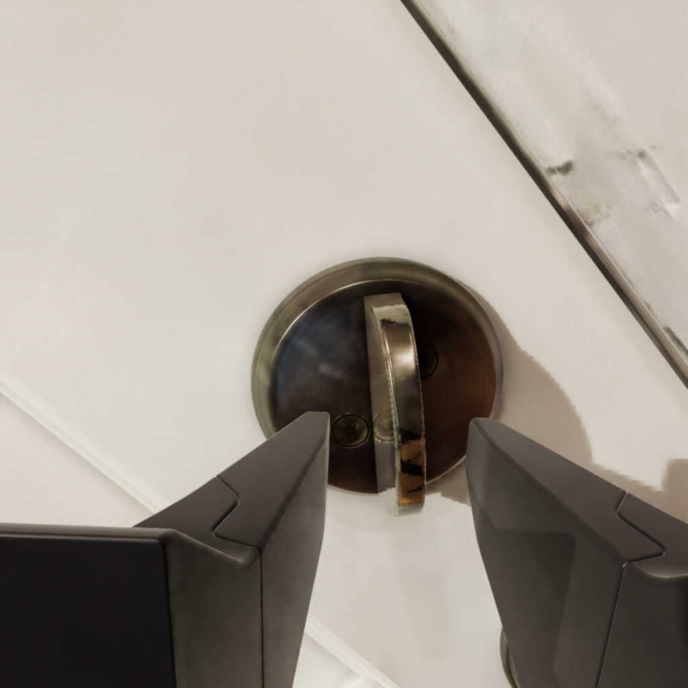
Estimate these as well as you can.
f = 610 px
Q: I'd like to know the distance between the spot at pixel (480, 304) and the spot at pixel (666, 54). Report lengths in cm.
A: 6.3 centimeters
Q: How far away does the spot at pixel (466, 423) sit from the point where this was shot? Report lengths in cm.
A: 15.2 centimeters
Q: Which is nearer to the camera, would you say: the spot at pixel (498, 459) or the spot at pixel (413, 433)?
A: The spot at pixel (498, 459)
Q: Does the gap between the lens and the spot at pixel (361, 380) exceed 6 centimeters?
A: Yes
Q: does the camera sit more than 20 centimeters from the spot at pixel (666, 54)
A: No
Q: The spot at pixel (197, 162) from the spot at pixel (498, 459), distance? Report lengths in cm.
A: 9.1 centimeters
